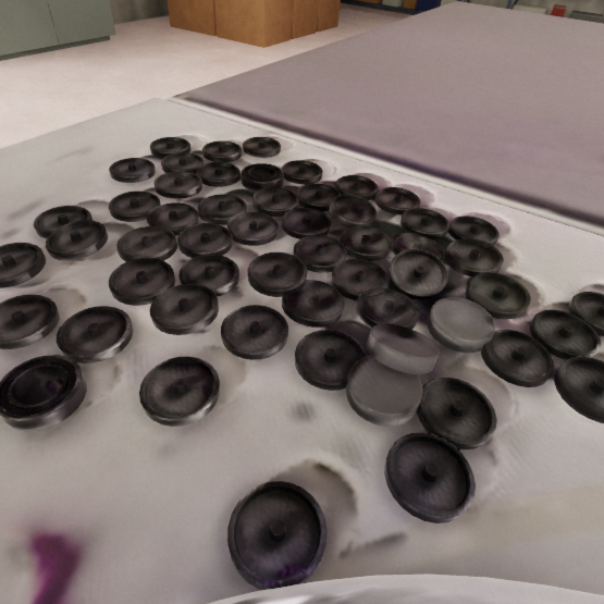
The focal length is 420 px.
Straight-line distance, the open black cap located at <26, 316> to the open black cup located at <59, 393> (cm)? A rough figure will do. Return JSON.
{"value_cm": 6}
how far away is pixel <327, 100> from the open dark grey disc located at <411, 271>
Give it in cm. A rough figure will do. Return JSON.
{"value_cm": 34}
Which has more distance from the camera: the open dark grey disc located at <411, 271> or the open black cap located at <26, 316>? Return JSON.
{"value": "open dark grey disc"}
Find the real distance, not the image one, between pixel <372, 418> and pixel <19, 183>. Give it in cm. A rough figure will do. Return JSON.
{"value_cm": 31}
The open black cup located at <59, 393> — depth (cm)? A rough figure will do. Return JSON.
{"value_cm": 18}
